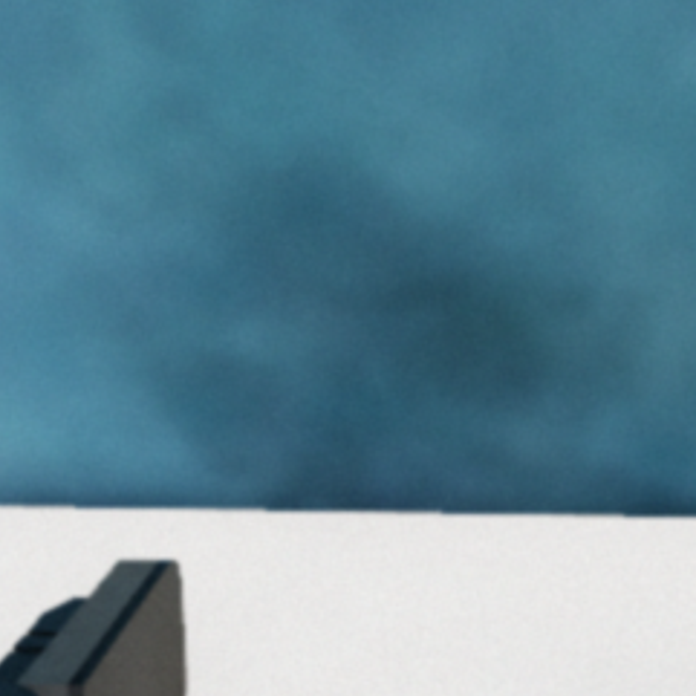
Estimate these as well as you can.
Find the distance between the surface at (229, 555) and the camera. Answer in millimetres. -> 177 mm
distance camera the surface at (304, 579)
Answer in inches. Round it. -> 7 in
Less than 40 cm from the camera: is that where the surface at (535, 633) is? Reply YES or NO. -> YES
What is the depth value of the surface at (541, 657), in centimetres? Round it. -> 16 cm
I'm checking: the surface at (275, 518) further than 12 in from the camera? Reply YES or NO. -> NO
